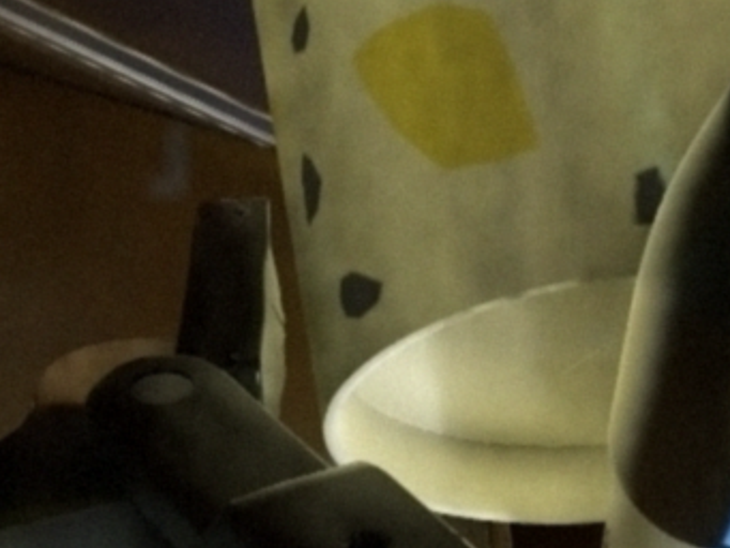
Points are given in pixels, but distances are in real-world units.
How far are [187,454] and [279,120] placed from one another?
0.05m

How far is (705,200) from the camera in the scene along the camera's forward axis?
0.296 ft

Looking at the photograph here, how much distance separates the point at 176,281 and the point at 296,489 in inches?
7.47

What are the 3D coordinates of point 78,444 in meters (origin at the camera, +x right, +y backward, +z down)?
(-0.023, -0.123, 0.013)

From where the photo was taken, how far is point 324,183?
14.3 centimetres

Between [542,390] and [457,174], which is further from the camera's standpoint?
[542,390]

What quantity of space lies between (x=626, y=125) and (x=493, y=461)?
5.8cm

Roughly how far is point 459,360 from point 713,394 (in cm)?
5.5

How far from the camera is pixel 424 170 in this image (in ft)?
0.43

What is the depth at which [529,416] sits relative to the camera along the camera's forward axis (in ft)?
0.55

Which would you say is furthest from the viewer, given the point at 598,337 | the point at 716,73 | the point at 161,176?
the point at 161,176

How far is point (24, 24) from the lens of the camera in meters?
0.28

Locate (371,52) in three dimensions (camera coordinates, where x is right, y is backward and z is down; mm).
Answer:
(1, -140, -20)

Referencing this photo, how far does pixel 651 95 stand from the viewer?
127 mm

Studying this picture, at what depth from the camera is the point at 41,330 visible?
0.875 feet

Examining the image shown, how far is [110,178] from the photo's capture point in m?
0.29

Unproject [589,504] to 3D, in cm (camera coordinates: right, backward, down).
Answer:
(2.5, -17.3, 2.5)

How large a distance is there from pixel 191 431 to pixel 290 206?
0.04 metres

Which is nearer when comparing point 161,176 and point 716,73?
point 716,73

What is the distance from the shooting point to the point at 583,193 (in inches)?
4.92

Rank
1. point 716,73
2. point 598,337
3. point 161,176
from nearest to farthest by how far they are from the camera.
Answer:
point 716,73, point 598,337, point 161,176

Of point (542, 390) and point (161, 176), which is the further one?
point (161, 176)

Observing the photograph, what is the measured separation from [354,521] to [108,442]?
26 millimetres
